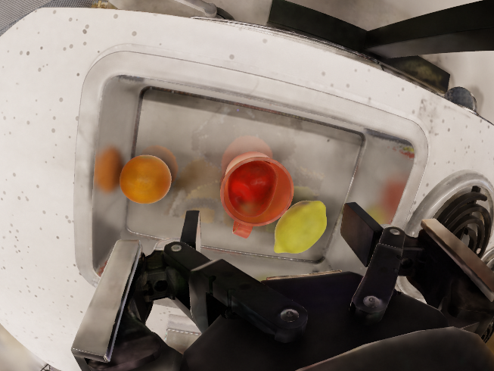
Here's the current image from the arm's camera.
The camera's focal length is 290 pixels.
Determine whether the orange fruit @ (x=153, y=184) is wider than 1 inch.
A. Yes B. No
A.
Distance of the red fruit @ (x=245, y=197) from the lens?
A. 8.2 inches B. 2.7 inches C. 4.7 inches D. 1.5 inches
A.
